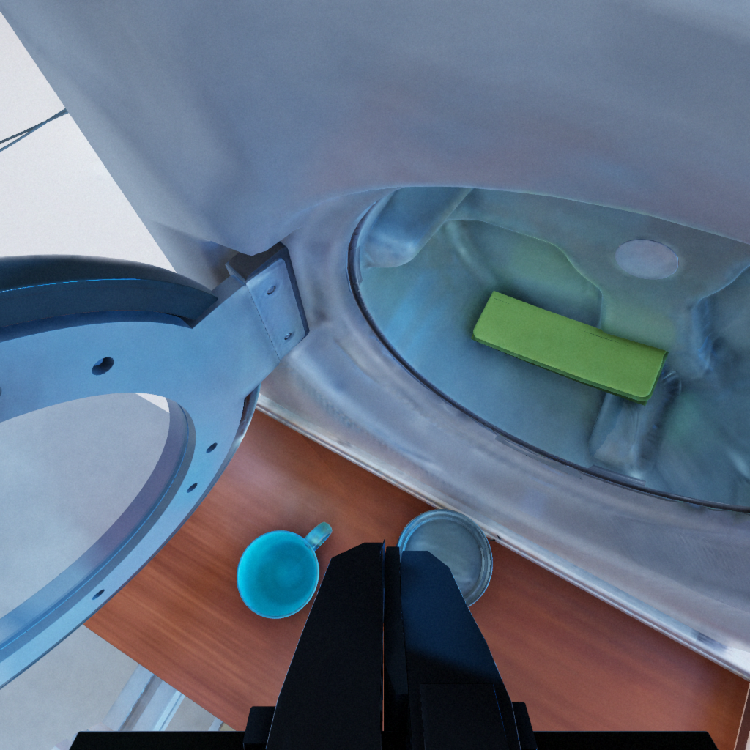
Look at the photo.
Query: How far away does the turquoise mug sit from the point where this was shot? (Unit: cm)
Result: 39.1
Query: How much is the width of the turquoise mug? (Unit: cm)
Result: 5.5
